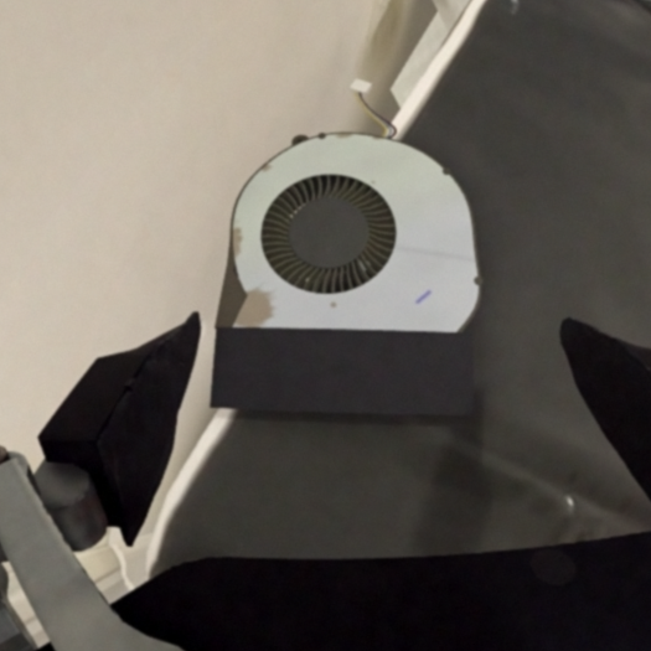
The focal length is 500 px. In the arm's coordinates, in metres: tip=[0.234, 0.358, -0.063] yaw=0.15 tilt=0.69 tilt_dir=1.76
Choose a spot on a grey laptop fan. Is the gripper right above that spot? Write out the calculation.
Grey laptop fan: pixel (403, 315)
Going straight down, the gripper lands at: (375, 330)
Error right in the picture ≈ 0.009 m
Error up in the picture ≈ 0.005 m
Picture right, in the arm's axes = (cos(yaw), sin(yaw)) = (cos(0.15), sin(0.15)) = (0.989, 0.149)
Picture up, in the arm's axes = (-sin(yaw), cos(yaw)) = (-0.149, 0.989)
Move = error right × picture right + error up × picture up = 0.009 × (0.989, 0.149) + 0.005 × (-0.149, 0.989) = (0.008, 0.006) m
Target = tip + move = (0.234, 0.358) + (0.008, 0.006) = (0.242, 0.364) m
Distance to move = √(0.008² + 0.006²) = 0.010 m
Lined up (within 0.02 m)? 0.010 < 0.02, so yes
